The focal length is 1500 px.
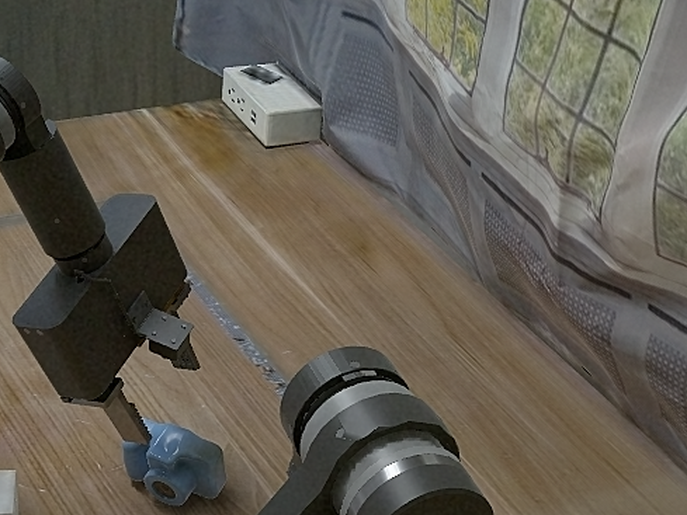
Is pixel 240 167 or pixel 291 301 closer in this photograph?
pixel 291 301

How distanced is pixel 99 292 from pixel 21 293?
0.421 m

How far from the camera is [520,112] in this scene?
1.308m

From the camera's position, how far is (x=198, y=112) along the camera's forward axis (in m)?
1.857

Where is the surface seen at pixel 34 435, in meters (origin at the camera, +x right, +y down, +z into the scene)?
(-0.262, 0.151, 1.275)

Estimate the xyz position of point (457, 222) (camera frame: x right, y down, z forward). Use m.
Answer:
(0.120, -0.037, 1.591)

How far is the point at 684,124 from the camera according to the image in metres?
1.106

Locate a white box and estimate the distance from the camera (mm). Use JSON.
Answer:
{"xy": [284, 103], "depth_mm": 1785}

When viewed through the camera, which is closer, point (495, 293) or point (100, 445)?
point (100, 445)

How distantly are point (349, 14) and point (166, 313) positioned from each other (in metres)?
0.697

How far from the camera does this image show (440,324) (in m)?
1.470

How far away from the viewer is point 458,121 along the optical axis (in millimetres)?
1435

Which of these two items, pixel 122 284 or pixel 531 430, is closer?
pixel 122 284

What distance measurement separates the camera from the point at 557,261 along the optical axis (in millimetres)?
1313

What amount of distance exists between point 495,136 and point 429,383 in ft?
0.768

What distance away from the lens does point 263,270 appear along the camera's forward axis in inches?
60.59

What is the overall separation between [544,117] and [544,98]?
15 millimetres

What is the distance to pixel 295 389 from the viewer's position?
641mm
